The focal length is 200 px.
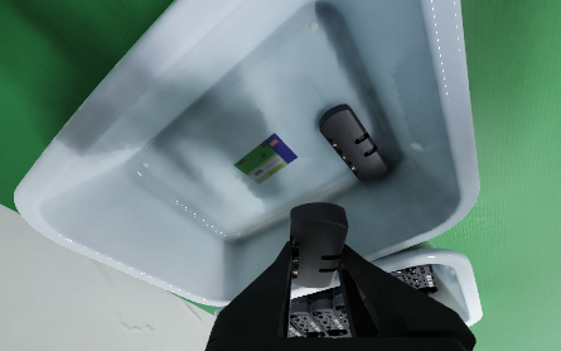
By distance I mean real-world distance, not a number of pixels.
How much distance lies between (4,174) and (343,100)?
1.220ft

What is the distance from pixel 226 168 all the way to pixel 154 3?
0.137 metres

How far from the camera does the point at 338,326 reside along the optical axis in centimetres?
28.5

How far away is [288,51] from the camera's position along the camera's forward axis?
0.146m

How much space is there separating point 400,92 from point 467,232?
262mm

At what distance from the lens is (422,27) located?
0.240 feet

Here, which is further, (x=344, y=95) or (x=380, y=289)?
(x=344, y=95)

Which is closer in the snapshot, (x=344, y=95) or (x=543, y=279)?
(x=344, y=95)

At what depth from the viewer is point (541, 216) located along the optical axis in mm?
232

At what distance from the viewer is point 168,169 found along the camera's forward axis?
22.1 centimetres

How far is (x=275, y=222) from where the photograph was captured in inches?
10.20

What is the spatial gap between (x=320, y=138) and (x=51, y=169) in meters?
0.183

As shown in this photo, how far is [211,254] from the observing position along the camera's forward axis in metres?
0.258

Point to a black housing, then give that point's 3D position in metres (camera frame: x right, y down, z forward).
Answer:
(320, 235), at (0.023, 0.032, 0.107)

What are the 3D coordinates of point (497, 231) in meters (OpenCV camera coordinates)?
(0.296, 0.075, 0.253)

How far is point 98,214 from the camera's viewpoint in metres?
0.188

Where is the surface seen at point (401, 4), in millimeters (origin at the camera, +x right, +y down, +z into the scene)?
(50, -70, 76)

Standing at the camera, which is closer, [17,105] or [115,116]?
[115,116]
